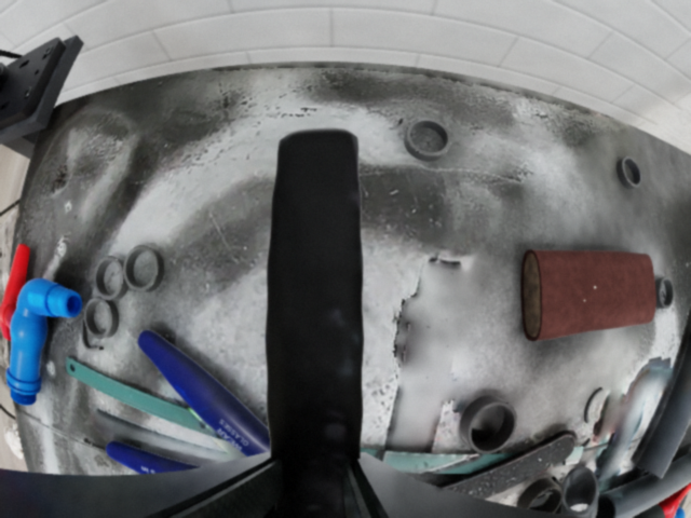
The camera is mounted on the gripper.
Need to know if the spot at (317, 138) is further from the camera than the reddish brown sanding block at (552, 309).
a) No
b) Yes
a
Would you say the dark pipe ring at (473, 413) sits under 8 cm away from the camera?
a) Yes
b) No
b
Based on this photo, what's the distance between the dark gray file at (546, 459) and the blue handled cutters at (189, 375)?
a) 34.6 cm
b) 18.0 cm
b
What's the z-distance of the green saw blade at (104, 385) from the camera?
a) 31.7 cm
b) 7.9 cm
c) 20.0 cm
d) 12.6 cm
d
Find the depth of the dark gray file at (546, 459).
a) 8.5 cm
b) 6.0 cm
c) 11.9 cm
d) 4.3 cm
c
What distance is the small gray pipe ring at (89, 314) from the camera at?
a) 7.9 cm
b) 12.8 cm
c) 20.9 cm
b
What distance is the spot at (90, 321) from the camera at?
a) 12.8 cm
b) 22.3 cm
a
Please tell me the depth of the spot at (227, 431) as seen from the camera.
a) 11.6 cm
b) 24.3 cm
a
